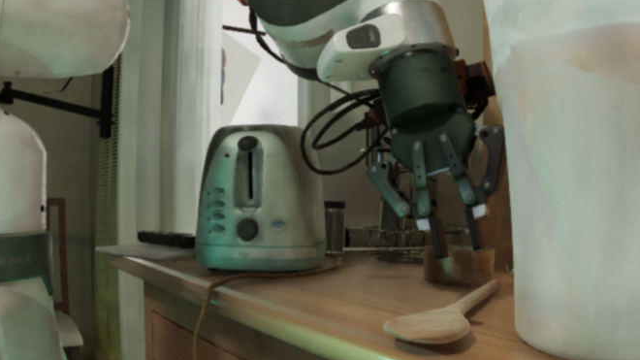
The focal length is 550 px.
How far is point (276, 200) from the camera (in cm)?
64.4
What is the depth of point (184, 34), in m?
1.88
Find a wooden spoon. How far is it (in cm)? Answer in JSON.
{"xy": [451, 324], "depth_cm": 35.7}
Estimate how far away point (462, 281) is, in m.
0.59
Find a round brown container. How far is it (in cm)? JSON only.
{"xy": [481, 272], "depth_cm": 58.7}
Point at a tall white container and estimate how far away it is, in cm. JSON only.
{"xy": [584, 165], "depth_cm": 27.7}
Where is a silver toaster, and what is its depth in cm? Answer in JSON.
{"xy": [266, 185], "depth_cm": 64.5}
